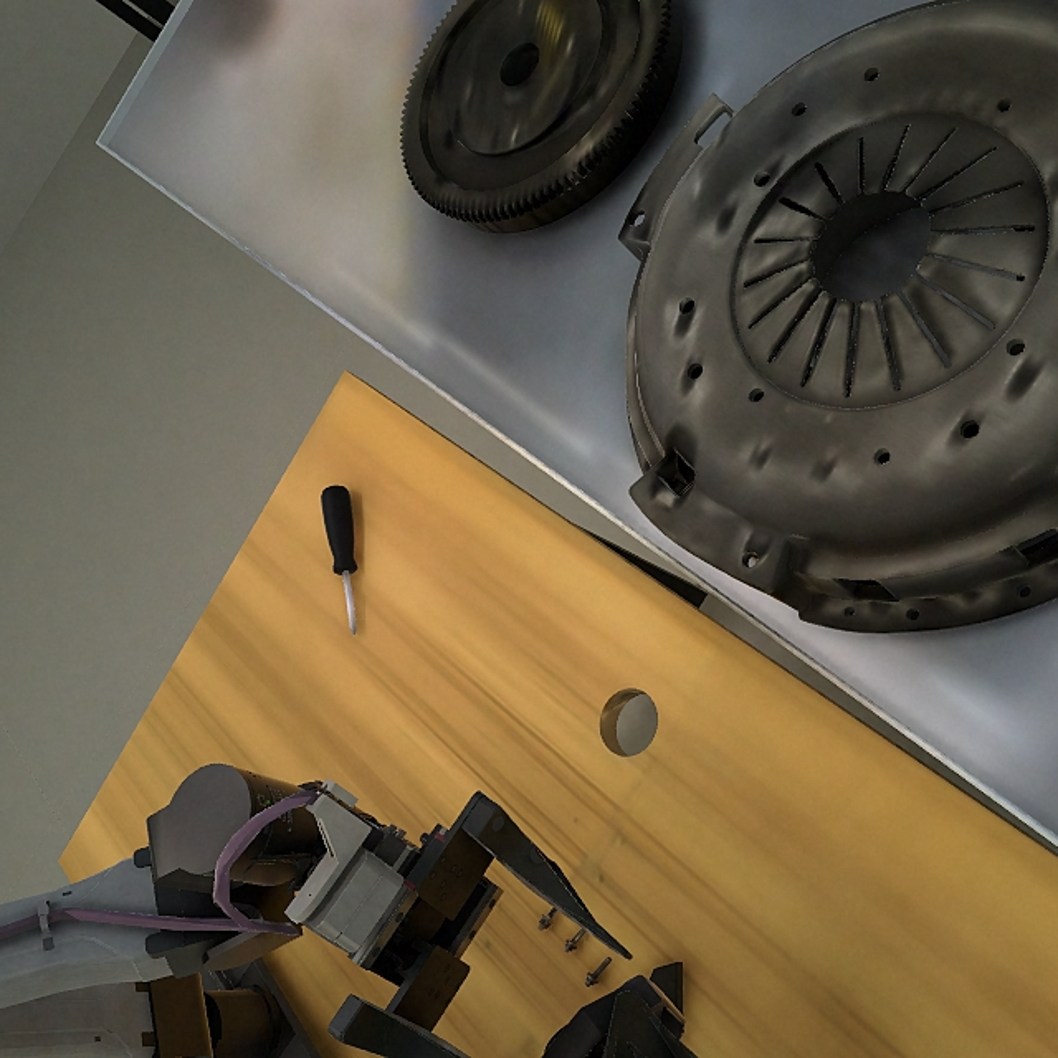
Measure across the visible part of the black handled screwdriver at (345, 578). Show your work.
Actual size ≈ 15.0 cm
Opposite edges: (333, 484), (352, 634)
Size in pixels = √((352 - 333)² + (634 - 484)²) = 151 px
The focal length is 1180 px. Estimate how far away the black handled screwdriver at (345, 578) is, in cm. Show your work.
Distance from the camera = focal length × actual size / size in pixels = 1180 × 15.0 / 151 = 117.2 cm
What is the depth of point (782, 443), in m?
0.719
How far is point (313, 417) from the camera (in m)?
2.378
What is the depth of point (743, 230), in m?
0.786
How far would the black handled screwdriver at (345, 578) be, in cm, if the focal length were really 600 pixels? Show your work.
Distance from the camera = focal length × actual size / size in pixels = 600 × 15.0 / 151 = 59.6 cm
